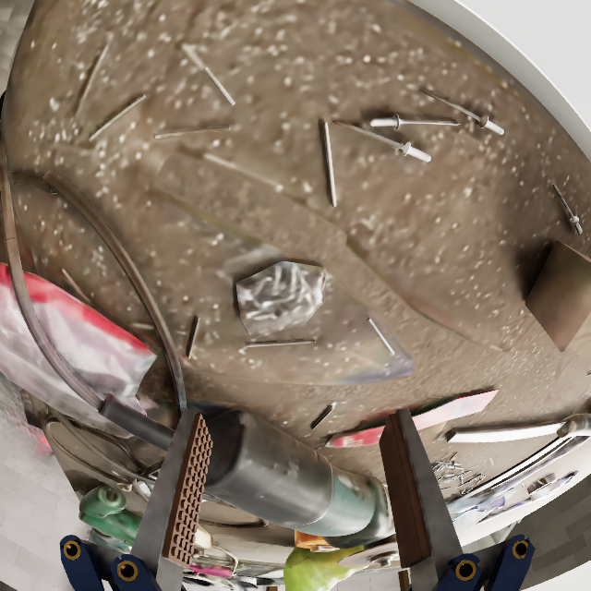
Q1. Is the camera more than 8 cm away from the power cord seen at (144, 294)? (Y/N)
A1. Y

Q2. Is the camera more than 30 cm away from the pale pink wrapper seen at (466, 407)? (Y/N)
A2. N

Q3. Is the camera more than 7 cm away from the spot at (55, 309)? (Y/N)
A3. Y

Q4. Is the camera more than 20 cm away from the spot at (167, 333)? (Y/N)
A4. N

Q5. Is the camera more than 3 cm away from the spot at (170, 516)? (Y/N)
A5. Y

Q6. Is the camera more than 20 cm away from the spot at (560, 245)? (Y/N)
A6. N

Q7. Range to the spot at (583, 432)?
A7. roughly 21.6 cm

